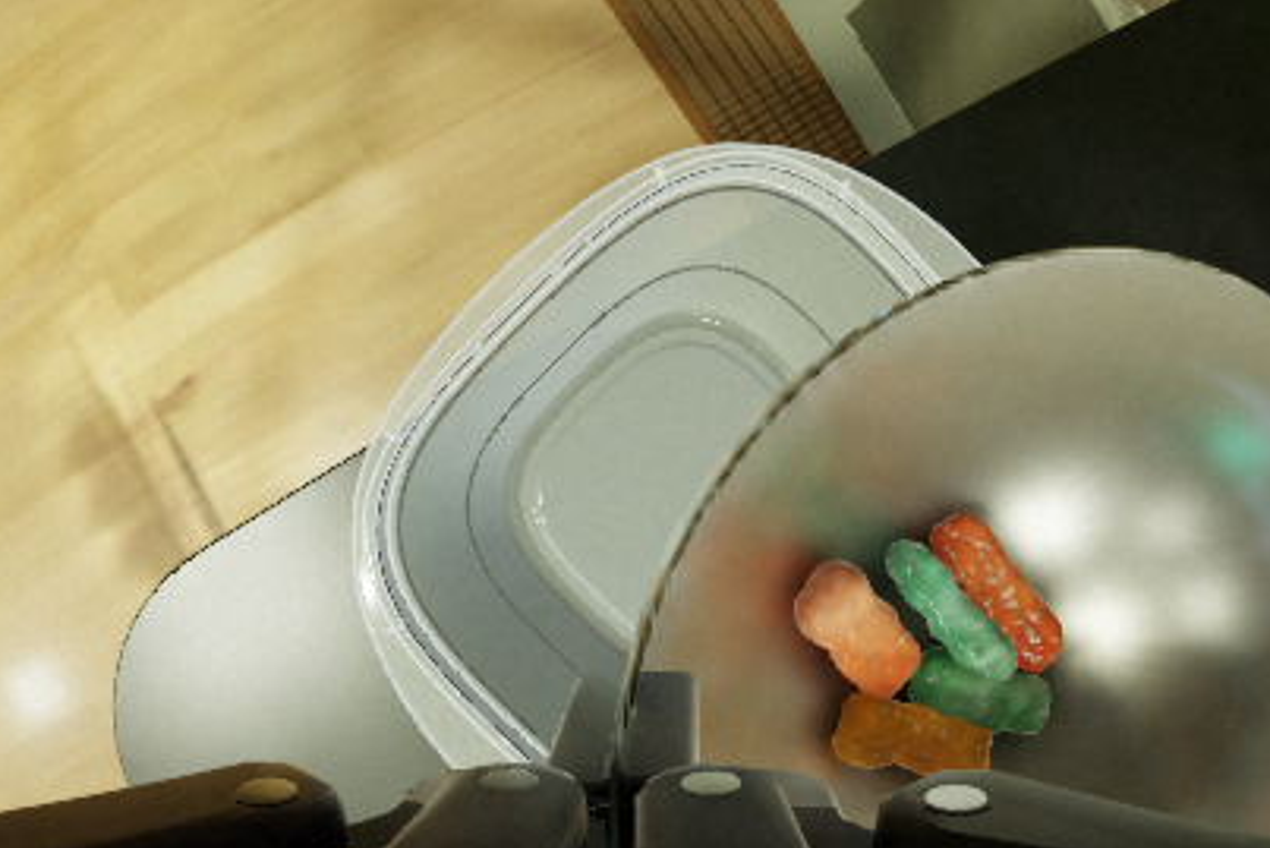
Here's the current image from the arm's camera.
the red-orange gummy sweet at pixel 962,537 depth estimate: 157 mm
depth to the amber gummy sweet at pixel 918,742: 154 mm
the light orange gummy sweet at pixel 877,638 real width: 13 mm
